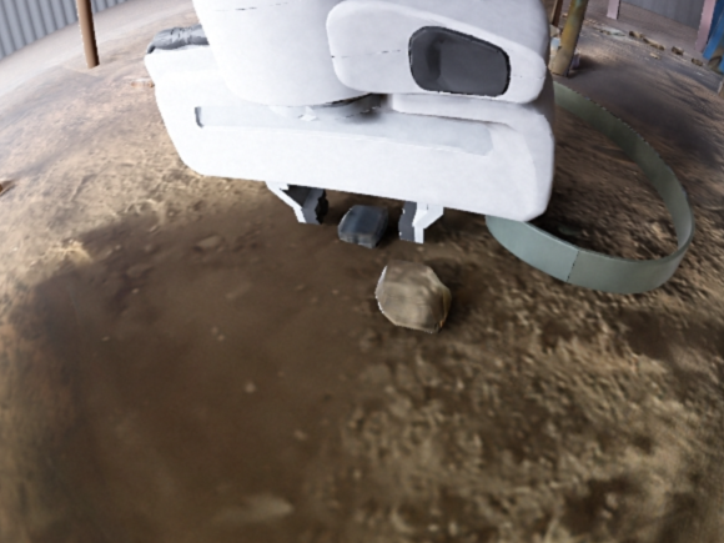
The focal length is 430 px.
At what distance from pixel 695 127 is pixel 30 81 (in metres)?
1.302

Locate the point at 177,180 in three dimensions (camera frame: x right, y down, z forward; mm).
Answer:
(-153, -77, 328)

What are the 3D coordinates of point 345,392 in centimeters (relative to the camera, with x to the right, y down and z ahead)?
(-0.7, 5.2, 17.9)

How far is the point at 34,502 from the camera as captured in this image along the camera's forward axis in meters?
0.132

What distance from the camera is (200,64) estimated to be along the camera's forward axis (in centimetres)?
17.3

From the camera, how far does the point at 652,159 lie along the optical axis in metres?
0.301

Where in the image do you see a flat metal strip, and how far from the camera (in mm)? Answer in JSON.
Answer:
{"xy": [561, 261], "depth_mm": 218}

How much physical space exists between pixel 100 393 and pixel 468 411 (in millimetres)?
175

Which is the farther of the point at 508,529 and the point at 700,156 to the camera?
the point at 700,156

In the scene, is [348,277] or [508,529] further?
[348,277]

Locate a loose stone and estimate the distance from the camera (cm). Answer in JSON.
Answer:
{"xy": [420, 291], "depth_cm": 20.1}

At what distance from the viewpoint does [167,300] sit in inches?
8.82

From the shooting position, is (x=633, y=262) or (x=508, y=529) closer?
(x=508, y=529)

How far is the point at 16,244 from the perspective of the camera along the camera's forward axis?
0.911 ft

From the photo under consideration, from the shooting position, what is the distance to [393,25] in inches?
4.34

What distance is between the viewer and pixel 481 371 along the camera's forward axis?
185 millimetres

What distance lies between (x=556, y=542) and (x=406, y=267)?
14.5 centimetres

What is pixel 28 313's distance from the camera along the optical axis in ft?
0.718

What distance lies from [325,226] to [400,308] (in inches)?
3.72

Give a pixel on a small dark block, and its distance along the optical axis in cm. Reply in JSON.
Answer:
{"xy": [360, 224], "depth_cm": 25.5}
